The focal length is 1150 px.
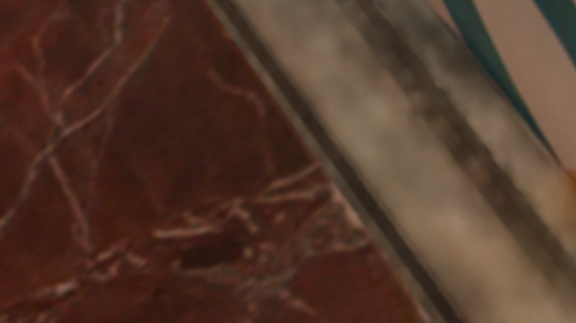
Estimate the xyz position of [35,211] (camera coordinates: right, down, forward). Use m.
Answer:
(-0.048, 0.010, 0.218)

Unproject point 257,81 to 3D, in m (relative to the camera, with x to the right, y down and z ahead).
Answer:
(-0.006, -0.016, 0.229)

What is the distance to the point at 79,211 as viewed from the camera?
0.718 ft

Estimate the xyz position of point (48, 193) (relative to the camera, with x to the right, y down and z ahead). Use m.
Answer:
(-0.046, 0.006, 0.219)

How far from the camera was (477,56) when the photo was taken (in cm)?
28.6

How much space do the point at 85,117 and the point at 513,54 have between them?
10.3 centimetres

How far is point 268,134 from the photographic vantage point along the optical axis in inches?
8.91

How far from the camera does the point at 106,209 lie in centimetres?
21.9

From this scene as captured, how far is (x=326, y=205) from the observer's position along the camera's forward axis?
223 mm

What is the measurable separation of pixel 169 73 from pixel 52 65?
23 mm

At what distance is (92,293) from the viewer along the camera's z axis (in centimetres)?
21.4

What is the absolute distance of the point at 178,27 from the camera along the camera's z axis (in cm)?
23.2

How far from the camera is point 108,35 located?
0.23m

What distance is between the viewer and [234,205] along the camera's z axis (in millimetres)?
221
